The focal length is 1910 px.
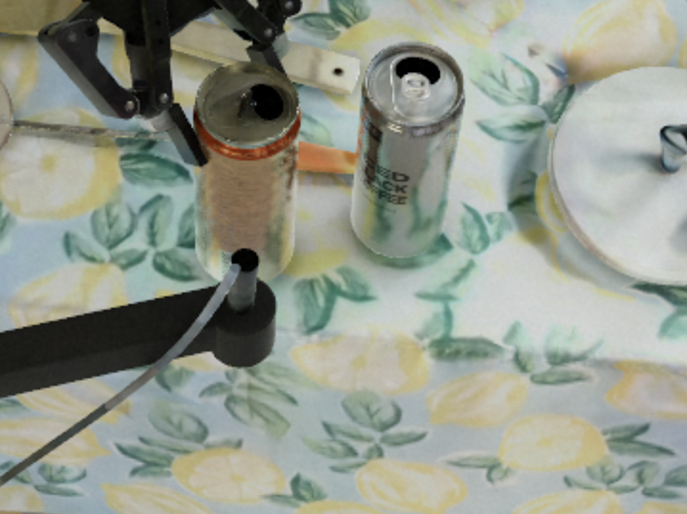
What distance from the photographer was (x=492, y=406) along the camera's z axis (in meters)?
1.183

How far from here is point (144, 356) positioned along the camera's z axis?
2.591 feet

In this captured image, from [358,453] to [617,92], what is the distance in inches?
11.34

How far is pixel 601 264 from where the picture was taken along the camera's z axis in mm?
1158

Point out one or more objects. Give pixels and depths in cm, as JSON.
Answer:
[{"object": "orange can", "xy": [261, 178], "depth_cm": 103.4}]

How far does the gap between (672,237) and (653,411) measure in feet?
0.365

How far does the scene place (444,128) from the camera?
1032 mm

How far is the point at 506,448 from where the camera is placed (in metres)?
1.231

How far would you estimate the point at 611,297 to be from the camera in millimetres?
1148

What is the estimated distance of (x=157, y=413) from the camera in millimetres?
1231

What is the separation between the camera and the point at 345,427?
1224mm

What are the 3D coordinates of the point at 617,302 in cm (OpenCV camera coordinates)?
(16.4, 2.8, 114.6)

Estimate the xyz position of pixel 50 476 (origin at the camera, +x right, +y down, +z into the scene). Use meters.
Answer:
(-0.196, 0.148, 1.339)

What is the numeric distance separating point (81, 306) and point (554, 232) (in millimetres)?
284
